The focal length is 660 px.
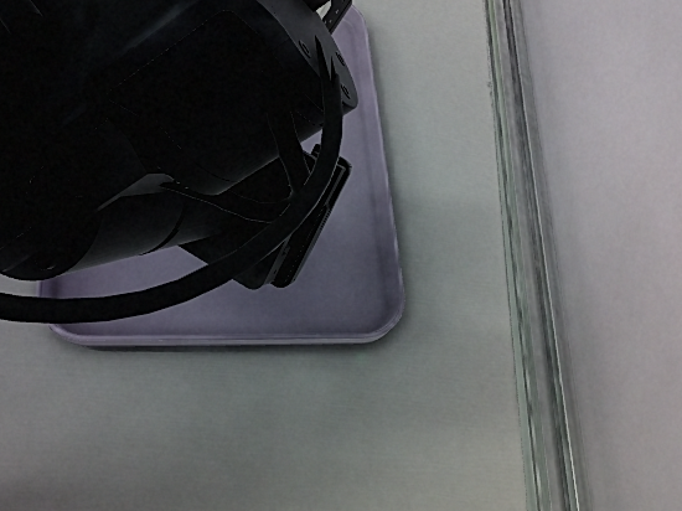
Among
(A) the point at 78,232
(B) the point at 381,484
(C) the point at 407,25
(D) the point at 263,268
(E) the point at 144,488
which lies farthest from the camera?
(C) the point at 407,25

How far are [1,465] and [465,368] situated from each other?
0.897 feet

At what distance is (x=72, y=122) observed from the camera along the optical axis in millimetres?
157

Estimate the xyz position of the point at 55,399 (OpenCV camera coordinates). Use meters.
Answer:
(-0.159, 0.080, 0.368)

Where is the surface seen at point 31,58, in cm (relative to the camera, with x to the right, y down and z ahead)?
(-7.9, -5.0, 17.0)

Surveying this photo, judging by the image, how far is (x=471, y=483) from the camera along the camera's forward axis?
1.286ft

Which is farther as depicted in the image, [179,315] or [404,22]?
[404,22]

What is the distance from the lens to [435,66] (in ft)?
1.828

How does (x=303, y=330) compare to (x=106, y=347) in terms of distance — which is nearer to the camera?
(x=106, y=347)

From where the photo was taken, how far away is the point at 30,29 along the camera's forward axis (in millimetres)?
165

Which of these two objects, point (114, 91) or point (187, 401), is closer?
point (114, 91)

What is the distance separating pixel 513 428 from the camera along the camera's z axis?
414 millimetres

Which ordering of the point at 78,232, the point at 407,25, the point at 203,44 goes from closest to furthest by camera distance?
the point at 203,44
the point at 78,232
the point at 407,25

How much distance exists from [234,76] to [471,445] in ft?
1.002

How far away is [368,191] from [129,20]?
0.328 metres

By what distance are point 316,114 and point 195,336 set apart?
0.769 ft

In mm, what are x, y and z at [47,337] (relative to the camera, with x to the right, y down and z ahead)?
(-169, 48, 384)

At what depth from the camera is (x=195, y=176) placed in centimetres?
18.8

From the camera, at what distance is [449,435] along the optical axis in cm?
40.3

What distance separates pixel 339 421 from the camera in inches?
15.51

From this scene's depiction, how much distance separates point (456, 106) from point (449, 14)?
0.109 m

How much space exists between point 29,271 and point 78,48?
0.072 meters

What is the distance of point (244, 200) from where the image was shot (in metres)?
0.217
